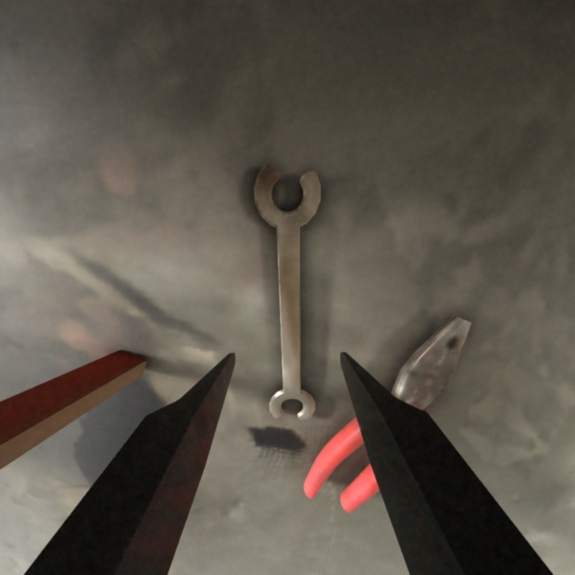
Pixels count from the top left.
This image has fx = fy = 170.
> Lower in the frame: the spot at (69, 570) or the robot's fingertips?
the spot at (69, 570)
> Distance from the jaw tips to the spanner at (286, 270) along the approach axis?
36mm
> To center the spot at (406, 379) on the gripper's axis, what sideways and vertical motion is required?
84mm to the right, 44mm down
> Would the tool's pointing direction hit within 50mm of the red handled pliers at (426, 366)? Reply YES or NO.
NO
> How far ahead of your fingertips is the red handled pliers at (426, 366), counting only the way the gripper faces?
27mm
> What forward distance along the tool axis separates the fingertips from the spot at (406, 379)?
28mm
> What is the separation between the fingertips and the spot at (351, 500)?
188mm
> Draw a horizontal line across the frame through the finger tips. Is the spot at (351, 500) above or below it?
below
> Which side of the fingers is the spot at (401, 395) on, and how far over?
82mm to the right
